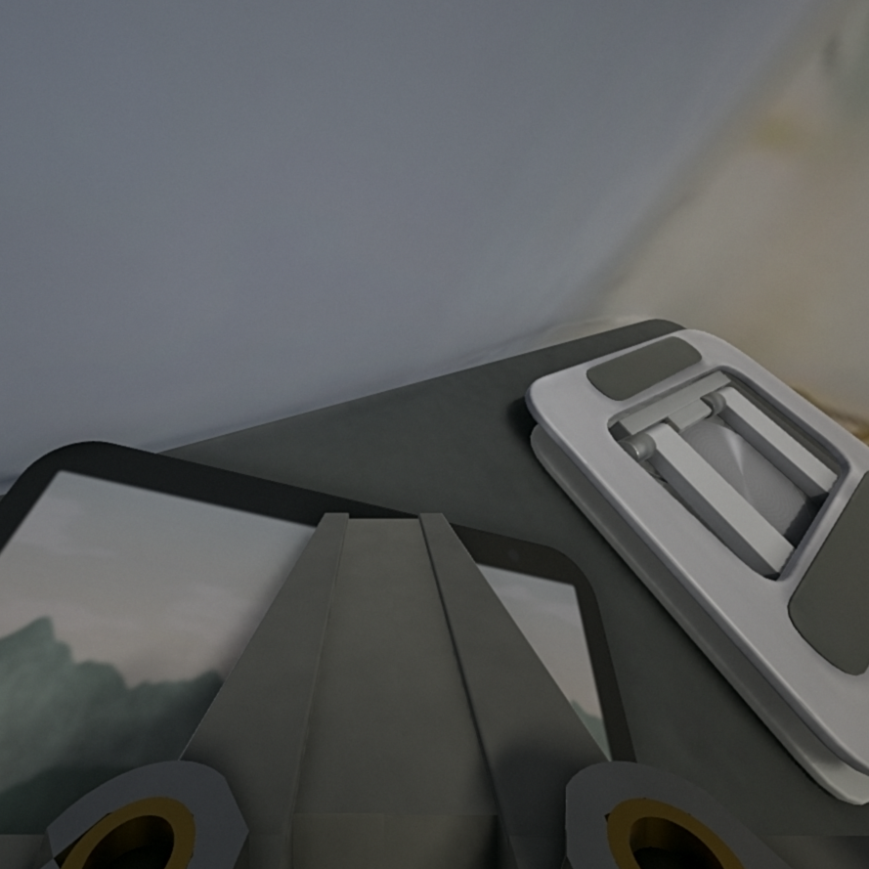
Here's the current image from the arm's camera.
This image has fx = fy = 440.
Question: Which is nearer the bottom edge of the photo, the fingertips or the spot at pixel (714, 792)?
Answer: The spot at pixel (714, 792).

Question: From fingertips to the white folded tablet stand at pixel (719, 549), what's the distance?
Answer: Approximately 96 millimeters.

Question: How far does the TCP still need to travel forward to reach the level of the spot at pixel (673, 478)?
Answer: Approximately 59 millimeters.

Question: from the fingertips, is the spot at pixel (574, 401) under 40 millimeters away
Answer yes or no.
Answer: No.

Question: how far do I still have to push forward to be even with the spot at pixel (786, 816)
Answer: Approximately 9 millimeters.

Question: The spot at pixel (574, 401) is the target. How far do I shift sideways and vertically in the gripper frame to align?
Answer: Right by 62 millimeters, up by 28 millimeters.

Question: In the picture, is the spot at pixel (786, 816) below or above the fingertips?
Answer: Below.

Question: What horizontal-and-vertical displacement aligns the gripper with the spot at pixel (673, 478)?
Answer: Right by 95 millimeters, up by 3 millimeters.

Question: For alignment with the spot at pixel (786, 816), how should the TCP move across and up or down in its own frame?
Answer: Right by 86 millimeters, down by 56 millimeters.

